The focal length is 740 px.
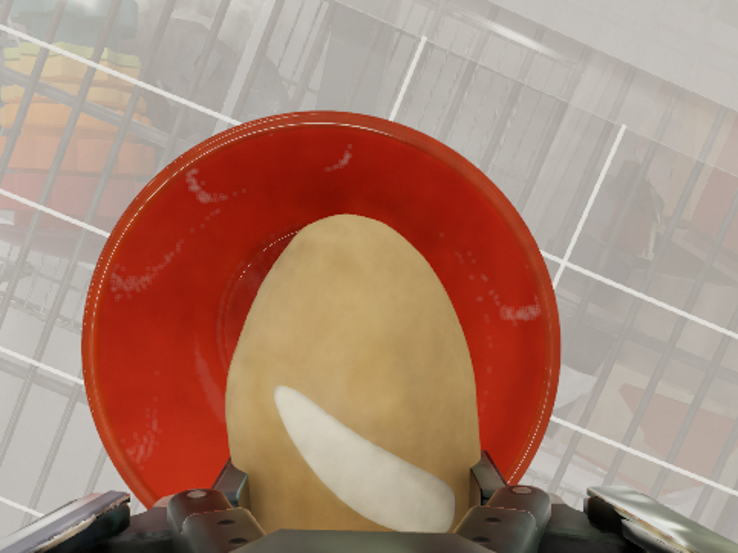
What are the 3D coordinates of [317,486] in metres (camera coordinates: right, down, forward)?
(-0.012, 0.047, 0.166)

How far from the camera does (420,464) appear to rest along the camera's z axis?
167mm

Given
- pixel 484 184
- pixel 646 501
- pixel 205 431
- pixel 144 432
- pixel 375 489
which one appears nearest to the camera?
pixel 646 501

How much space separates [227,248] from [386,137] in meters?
0.084

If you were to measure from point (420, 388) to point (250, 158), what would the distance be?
12.0 cm

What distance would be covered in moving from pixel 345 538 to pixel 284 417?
9.6cm

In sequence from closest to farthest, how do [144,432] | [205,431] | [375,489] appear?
[375,489] < [144,432] < [205,431]

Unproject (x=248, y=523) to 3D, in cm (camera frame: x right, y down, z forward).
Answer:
(-2.1, 4.2, 12.6)

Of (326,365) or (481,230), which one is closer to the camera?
(326,365)

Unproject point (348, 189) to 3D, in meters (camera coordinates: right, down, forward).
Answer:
(-0.008, -0.033, 0.277)

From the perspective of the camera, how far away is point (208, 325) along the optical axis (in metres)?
0.291

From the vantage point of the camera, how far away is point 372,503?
165 mm

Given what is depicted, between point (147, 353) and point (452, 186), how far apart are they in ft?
0.413

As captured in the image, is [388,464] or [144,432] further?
[144,432]

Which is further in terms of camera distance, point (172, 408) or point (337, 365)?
point (172, 408)

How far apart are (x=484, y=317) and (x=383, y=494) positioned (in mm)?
124

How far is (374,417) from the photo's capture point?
0.162 meters

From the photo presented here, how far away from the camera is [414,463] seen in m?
0.167

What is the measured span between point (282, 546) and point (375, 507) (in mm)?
103

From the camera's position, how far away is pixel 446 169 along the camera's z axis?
9.50 inches

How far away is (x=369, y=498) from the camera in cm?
16.5

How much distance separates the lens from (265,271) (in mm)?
293

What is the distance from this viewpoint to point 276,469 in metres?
0.168
